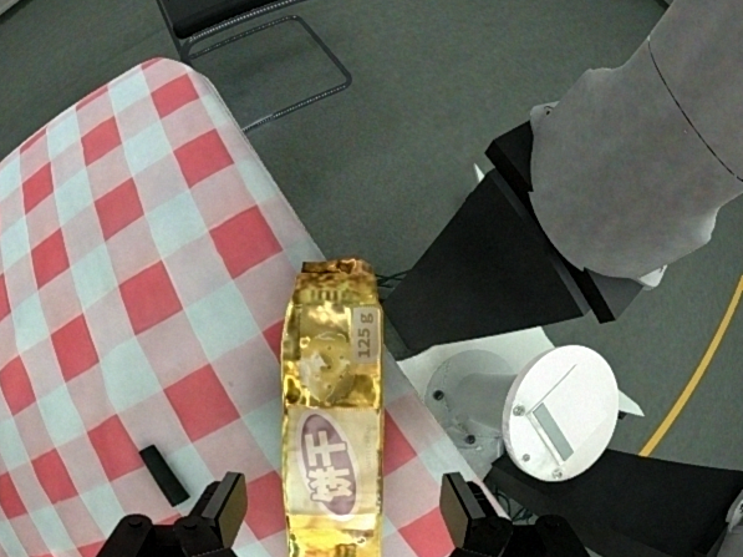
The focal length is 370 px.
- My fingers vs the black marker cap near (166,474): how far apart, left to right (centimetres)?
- Best guess: 11.5 cm left.
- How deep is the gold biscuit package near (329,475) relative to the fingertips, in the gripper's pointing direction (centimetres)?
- Around 2.2 cm to go.
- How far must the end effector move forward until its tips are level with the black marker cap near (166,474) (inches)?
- 2.0 in more.
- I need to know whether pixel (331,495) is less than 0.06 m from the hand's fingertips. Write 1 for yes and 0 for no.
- 1
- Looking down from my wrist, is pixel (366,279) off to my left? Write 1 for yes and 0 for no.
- 0
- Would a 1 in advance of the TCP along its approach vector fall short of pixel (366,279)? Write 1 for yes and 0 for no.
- 1
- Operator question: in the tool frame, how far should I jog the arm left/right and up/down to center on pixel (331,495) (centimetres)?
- You'd move 0.6 cm left and 1.8 cm down.
